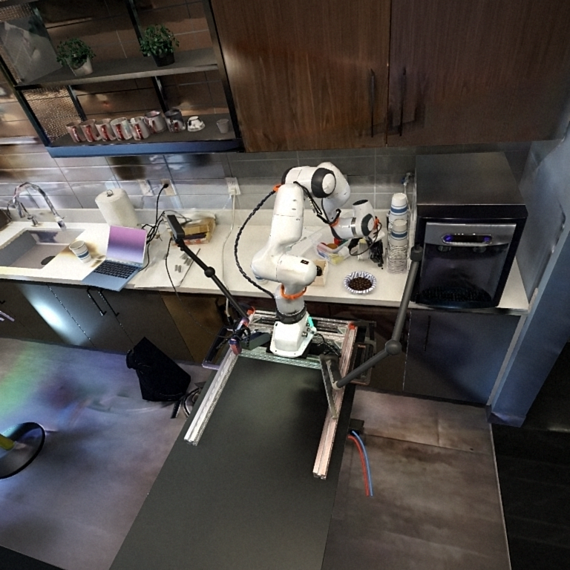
Compute the depth of the cupboard door located at <464, 363> in camera coordinates.

Close to 1.84 meters.

What is the distance between the camera and the black bag located at <161, 372>?

Maybe 2.41 meters.

What's the camera's distance to the mug located at <158, 120>?

1.79 meters.

Depth of the surface at <335, 551> from the viewer?

Approximately 1.72 meters.

What's the camera depth reading for the countertop appliance located at <491, 214>?

1.30 meters, roughly.

What depth does the camera see the surface at <319, 351> at?

Approximately 1.53 meters.

